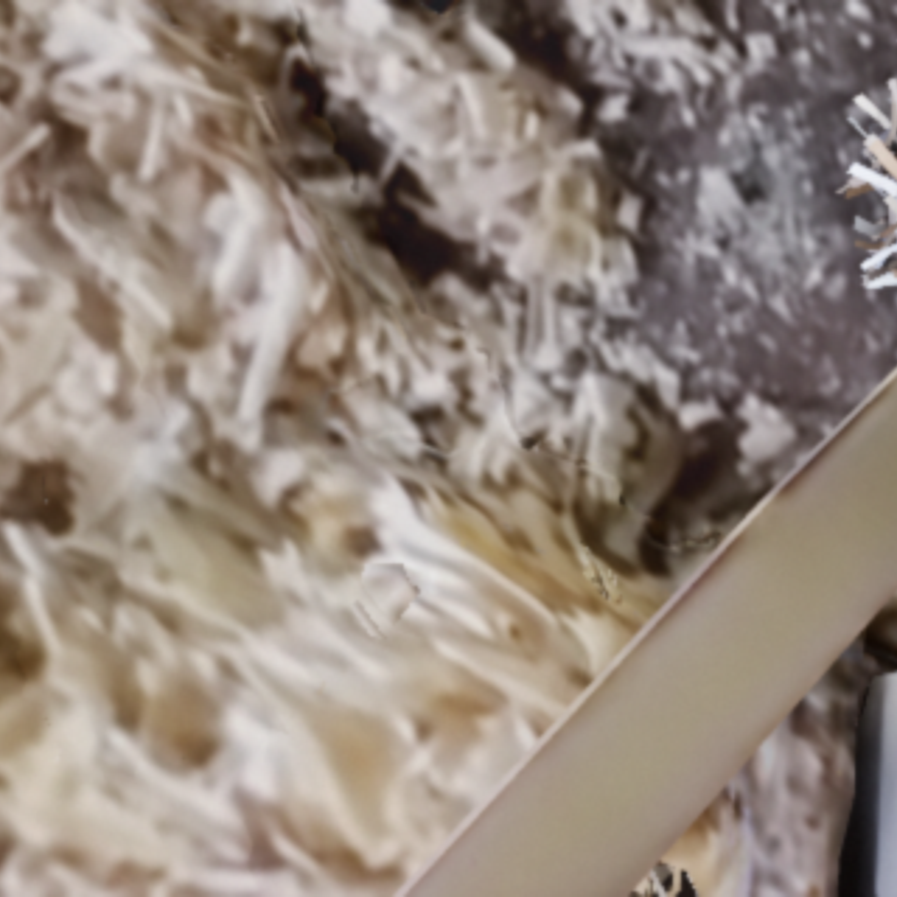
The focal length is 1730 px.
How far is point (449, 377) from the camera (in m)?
0.330
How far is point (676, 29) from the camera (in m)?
0.358
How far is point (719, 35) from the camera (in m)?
0.359
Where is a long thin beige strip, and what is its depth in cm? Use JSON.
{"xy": [632, 724], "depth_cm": 16.7}
